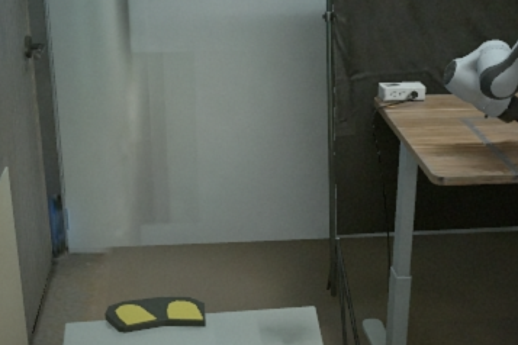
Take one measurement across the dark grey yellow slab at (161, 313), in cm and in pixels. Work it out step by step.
Physical span ≈ 29.4 cm
Edge pixels: (106, 317), (204, 310)
Apparent span = √((204 - 106)² + (317 - 310)²) = 98 px
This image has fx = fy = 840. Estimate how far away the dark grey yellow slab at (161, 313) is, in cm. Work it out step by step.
Distance = focal length · physical span / apparent span = 840 · 29.4 / 98 = 252.0 cm
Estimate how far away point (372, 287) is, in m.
3.364
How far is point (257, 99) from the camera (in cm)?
352.9
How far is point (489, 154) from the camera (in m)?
2.267
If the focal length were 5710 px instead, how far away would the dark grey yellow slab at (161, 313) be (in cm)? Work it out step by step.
Distance = focal length · physical span / apparent span = 5710 · 29.4 / 98 = 1713.0 cm
